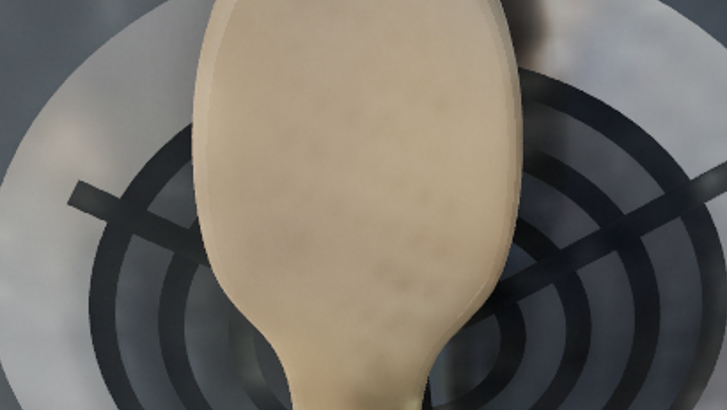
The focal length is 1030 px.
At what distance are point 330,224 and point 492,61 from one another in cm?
2.8

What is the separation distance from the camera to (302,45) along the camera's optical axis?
11.3 cm

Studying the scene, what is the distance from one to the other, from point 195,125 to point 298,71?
0.045ft

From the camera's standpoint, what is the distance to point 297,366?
0.443 feet

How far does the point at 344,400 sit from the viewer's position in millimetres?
138

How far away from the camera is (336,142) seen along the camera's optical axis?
0.389 feet

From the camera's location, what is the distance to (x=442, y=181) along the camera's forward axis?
0.121 meters

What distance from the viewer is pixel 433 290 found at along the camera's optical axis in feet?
0.419

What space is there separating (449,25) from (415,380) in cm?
4.9

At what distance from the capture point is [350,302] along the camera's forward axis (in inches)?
5.08

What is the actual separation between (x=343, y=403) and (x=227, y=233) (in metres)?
0.031

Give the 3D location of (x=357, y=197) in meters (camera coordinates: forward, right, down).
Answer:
(0.122, -0.001, -0.001)

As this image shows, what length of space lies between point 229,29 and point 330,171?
0.020 meters

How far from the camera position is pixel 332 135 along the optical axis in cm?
11.8

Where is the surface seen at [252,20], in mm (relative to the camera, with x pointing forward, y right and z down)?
(112, -12, -20)

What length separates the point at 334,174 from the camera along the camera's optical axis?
120 mm

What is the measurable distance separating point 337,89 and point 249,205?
0.018 m

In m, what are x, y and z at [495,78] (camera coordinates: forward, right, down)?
(0.115, 0.015, -0.014)
